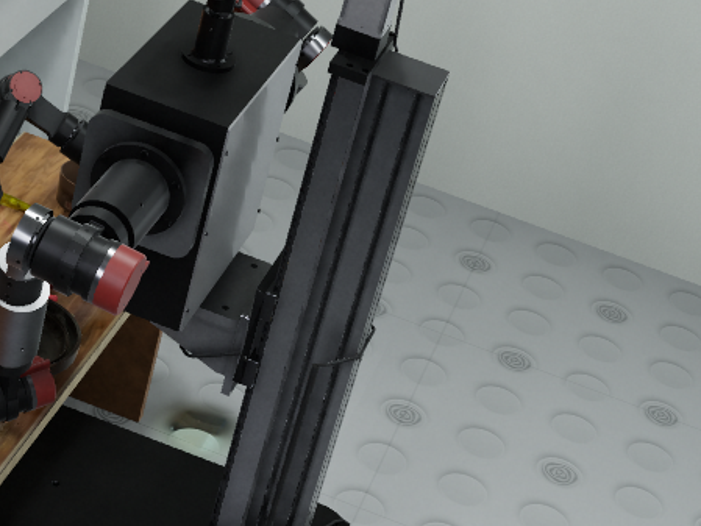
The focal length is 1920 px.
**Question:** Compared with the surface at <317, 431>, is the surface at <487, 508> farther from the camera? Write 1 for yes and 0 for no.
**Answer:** 1

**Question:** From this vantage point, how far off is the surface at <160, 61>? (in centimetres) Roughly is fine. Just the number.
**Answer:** 235

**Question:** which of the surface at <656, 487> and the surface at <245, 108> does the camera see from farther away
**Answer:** surface at <656, 487>

